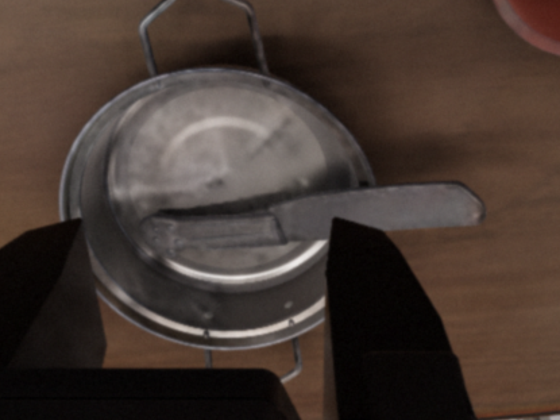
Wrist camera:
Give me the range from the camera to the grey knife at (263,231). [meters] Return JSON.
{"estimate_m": 0.245}
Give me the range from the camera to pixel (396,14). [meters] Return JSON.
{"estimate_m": 0.235}
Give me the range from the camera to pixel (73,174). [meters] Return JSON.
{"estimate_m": 0.233}
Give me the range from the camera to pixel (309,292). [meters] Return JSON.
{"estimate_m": 0.261}
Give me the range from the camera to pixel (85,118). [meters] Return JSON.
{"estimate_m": 0.253}
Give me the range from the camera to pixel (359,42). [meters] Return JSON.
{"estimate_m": 0.239}
